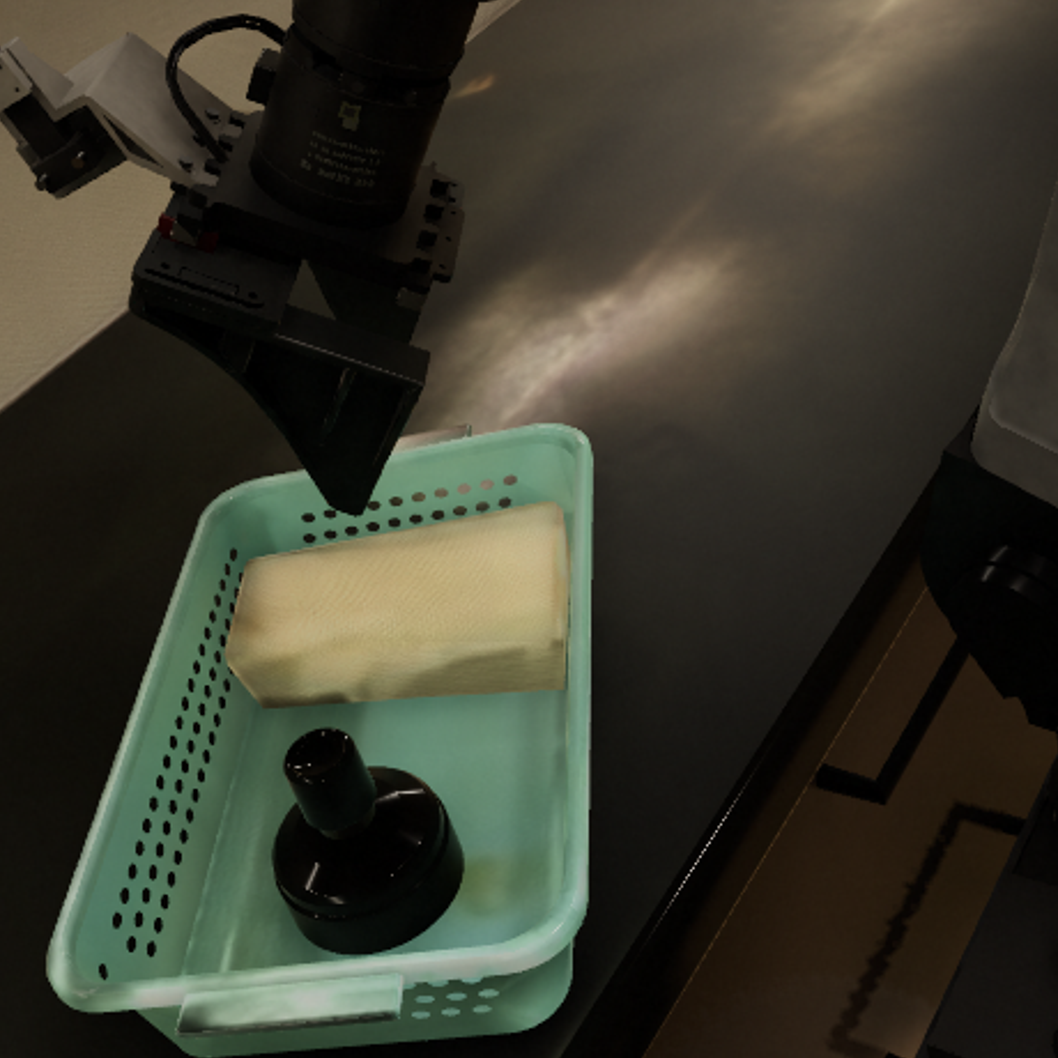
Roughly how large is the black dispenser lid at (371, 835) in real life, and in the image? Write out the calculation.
Real size ≈ 6.6 cm
Opposite edges: (356, 954), (380, 766)
Apparent size = √((380 - 356)² + (954 - 766)²) = 190 px
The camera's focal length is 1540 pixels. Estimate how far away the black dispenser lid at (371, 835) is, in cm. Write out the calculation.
Distance from the camera = focal length · real size / apparent size = 1540 · 6.6 / 190 = 53.5 cm
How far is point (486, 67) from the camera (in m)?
1.221
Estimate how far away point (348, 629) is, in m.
0.626
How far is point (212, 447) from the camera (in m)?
0.860
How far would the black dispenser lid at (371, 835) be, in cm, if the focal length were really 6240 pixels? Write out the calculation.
Distance from the camera = focal length · real size / apparent size = 6240 · 6.6 / 190 = 216.8 cm
